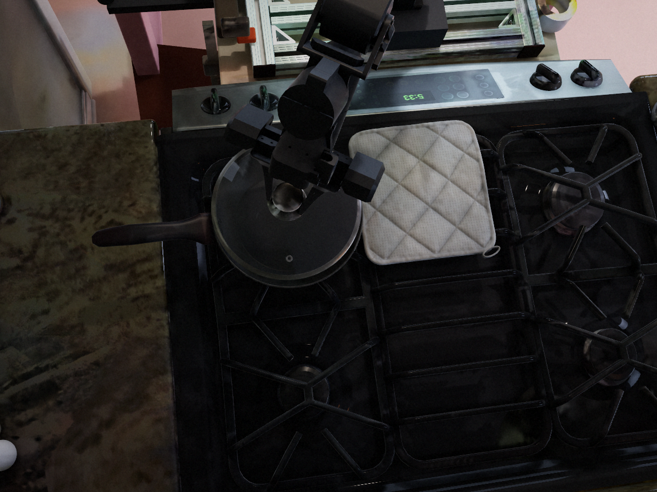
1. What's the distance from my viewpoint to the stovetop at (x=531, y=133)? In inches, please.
40.2 inches, roughly.
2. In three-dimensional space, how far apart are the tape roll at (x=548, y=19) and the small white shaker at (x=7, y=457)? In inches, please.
They're about 43.3 inches apart.
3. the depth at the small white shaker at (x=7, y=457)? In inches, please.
34.1 inches from the camera.
